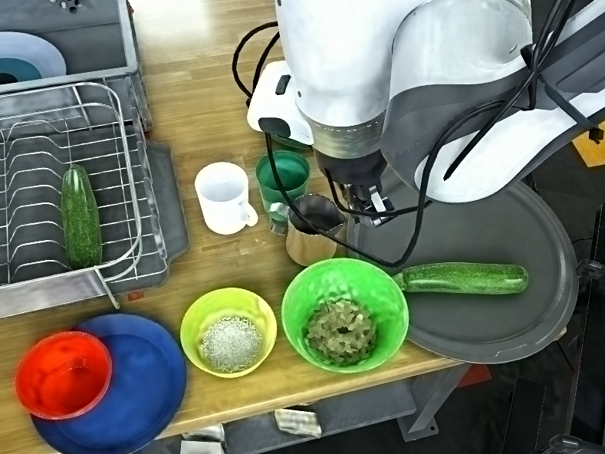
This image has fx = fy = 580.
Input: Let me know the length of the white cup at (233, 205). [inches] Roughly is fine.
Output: 4 in
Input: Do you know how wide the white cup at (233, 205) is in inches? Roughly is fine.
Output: 3 in
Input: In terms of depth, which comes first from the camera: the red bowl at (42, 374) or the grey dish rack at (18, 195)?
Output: The red bowl
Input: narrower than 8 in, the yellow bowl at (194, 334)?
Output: Yes
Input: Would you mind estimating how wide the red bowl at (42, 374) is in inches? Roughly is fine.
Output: 4 in
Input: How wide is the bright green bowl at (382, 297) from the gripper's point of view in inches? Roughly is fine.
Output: 6 in
